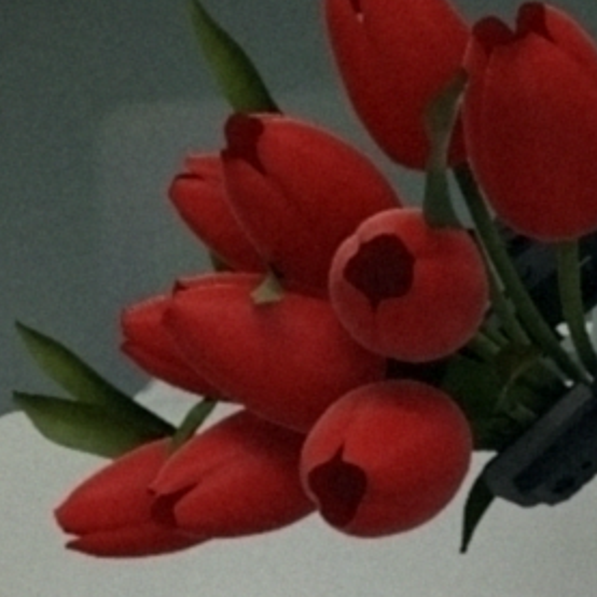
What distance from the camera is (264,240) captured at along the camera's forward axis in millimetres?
215

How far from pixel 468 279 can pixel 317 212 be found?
37mm

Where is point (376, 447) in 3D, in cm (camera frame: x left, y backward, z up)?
(-1.5, -18.3, -2.9)

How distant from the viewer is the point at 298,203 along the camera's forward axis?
20.7 cm

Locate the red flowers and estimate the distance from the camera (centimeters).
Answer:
(315,287), 22.7 centimeters

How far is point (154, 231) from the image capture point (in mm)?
2052

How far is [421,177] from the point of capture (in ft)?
6.560

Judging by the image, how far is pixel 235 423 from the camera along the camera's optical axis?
23.5 cm

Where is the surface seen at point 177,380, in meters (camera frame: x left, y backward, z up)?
(0.033, -0.257, -0.023)

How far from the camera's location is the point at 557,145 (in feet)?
0.616

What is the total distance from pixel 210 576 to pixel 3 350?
135.1cm

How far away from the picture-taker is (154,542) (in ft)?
0.834

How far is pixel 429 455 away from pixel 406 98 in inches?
3.10

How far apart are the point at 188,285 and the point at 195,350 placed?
0.63 inches

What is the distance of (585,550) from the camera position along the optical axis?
63.9 centimetres
